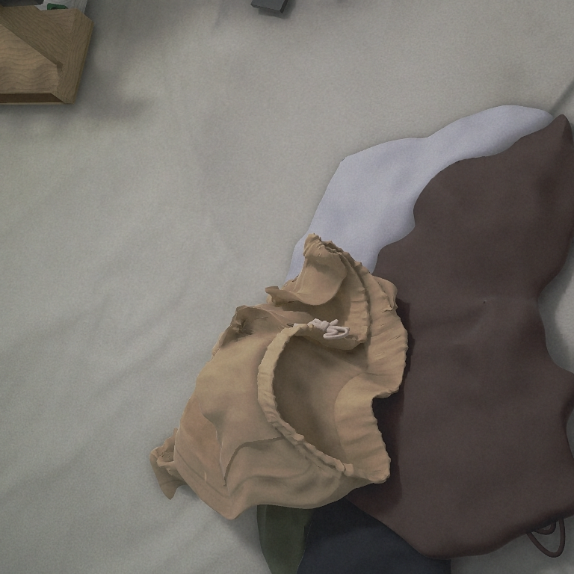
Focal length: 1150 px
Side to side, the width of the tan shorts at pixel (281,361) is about 18.5 centimeters.
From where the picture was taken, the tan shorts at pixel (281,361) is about 105.1 centimeters away.
